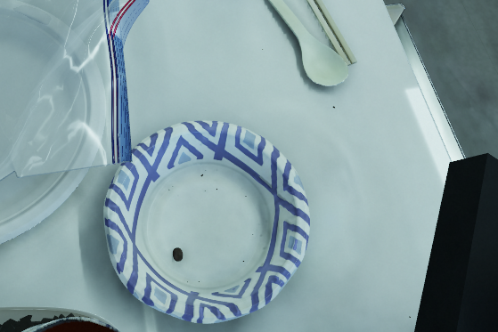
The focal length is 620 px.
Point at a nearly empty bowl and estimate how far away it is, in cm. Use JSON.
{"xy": [216, 174], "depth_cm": 50.3}
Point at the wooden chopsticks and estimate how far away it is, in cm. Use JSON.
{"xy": [336, 33], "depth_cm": 57.4}
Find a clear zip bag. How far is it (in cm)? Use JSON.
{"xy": [46, 60], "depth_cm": 45.1}
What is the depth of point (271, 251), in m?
0.462
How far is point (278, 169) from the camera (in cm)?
47.1
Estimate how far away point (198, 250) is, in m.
0.471
